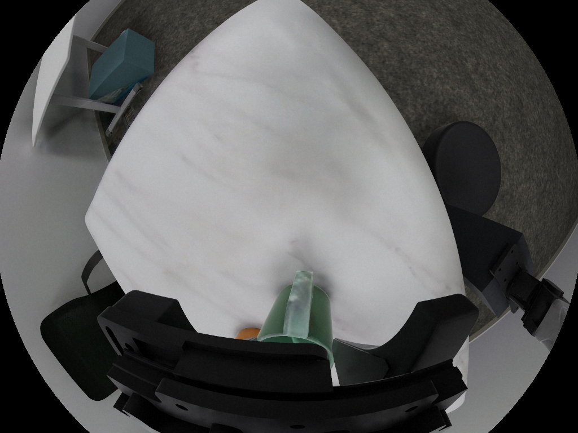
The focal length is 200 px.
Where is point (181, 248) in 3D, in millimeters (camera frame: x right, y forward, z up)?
(-176, 298, -52)

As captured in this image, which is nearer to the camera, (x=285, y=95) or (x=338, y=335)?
(x=285, y=95)

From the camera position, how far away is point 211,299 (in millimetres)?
311

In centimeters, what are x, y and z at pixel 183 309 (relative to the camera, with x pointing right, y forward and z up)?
(-20.9, 33.4, -18.3)

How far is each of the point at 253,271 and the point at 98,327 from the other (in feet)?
3.06

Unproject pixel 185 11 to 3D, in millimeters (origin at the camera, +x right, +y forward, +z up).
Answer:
(-751, 787, 1495)

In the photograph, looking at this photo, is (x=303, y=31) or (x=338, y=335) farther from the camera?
(x=338, y=335)

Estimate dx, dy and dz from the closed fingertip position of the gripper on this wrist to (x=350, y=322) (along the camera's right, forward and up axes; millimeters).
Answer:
(92, 142, -69)

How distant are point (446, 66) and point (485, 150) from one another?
0.55 m

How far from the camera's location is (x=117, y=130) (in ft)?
3.55

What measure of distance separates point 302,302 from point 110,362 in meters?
1.04

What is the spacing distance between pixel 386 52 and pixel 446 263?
107.1 centimetres

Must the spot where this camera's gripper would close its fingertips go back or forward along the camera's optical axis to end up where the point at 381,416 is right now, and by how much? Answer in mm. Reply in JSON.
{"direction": "back", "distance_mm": 116}

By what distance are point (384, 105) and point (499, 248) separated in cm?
35.0

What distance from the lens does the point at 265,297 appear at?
29.0cm

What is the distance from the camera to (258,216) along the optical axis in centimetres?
26.2

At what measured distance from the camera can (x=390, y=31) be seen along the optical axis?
673 mm

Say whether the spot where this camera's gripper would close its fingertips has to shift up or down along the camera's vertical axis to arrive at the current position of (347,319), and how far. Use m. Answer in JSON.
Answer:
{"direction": "down", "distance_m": 0.062}

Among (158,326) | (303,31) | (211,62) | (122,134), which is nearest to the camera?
(158,326)

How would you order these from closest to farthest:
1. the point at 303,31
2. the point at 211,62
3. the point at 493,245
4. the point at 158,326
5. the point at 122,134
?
1. the point at 158,326
2. the point at 303,31
3. the point at 211,62
4. the point at 493,245
5. the point at 122,134

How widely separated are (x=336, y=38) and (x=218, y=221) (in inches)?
12.24

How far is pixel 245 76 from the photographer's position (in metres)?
0.22

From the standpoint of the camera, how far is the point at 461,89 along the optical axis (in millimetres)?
673

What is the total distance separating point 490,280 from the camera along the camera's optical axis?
0.22 m

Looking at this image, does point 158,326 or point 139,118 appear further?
point 139,118

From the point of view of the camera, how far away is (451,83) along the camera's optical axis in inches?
26.79

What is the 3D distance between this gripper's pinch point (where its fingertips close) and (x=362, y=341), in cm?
22.1
